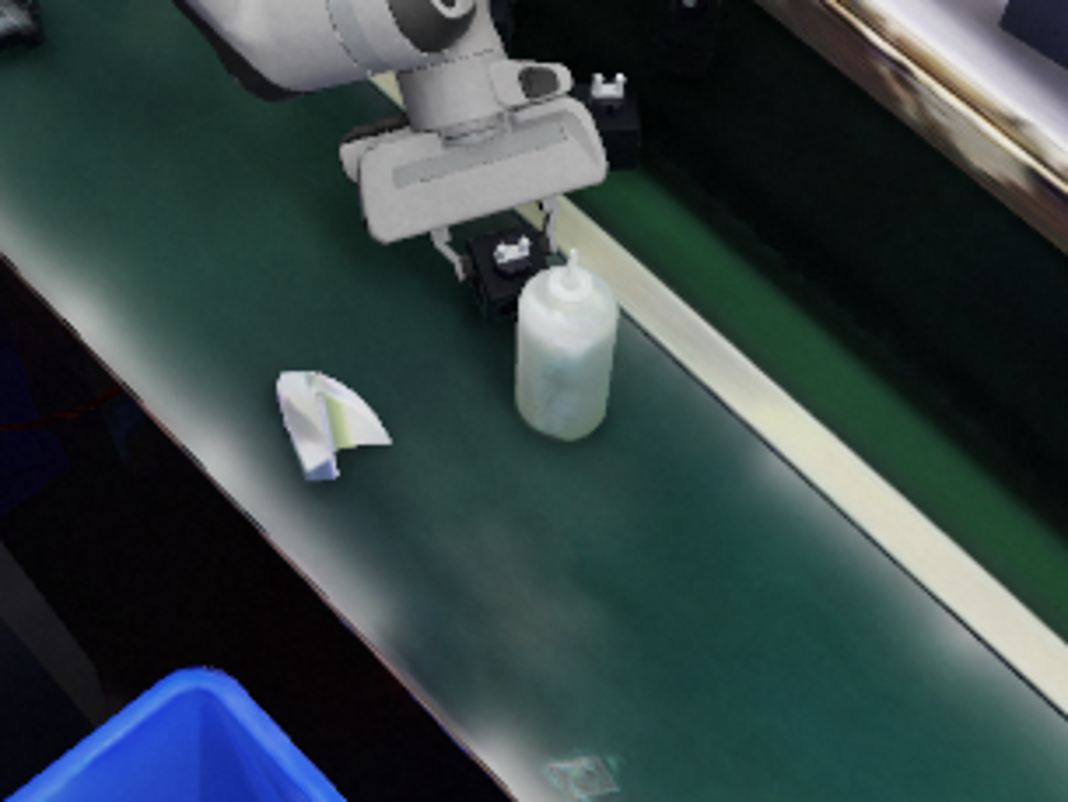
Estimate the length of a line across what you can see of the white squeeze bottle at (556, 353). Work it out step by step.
True size ≈ 7.1 cm
Edges: (518, 352), (612, 356)
Size in pixels = √((612 - 518)² + (356 - 352)²) = 94 px
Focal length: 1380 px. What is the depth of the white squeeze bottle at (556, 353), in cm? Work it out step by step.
Distance from the camera = focal length · true size / size in pixels = 1380 · 7.1 / 94 = 104.2 cm
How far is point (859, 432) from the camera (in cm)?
119.2
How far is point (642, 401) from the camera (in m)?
1.18
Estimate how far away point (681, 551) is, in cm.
112.2
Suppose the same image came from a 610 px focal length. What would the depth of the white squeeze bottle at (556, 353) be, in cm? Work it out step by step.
Distance from the camera = focal length · true size / size in pixels = 610 · 7.1 / 94 = 46.1 cm
